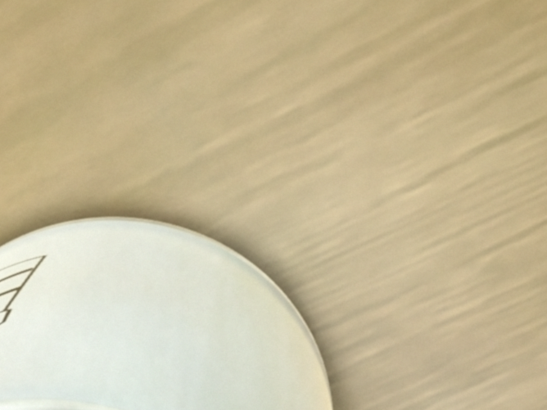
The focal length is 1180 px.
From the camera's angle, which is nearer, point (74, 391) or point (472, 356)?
point (74, 391)

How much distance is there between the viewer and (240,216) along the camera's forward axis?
0.269 metres

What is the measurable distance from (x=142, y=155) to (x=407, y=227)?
0.062m

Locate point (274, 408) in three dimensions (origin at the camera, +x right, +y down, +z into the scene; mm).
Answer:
(0, 35, 199)

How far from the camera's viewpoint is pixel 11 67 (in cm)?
26.1

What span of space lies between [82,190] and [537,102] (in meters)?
0.104

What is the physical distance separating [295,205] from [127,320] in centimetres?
7.7

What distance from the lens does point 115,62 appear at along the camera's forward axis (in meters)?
0.261

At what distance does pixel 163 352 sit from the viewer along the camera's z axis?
0.630 ft

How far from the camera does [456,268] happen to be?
0.894 feet

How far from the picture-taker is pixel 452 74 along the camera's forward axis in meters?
0.264

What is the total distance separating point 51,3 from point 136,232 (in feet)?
0.174

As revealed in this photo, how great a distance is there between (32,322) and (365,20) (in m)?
0.106

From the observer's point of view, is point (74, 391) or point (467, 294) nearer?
point (74, 391)

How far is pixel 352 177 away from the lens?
0.268 meters

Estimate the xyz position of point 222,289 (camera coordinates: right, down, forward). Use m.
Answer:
(-0.010, 0.017, 0.233)

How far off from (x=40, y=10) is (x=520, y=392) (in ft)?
0.464

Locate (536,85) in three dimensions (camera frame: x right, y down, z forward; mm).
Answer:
(59, -27, 265)

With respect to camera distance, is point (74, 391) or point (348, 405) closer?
point (74, 391)

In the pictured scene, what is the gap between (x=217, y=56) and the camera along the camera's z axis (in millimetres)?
262

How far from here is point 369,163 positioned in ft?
0.876
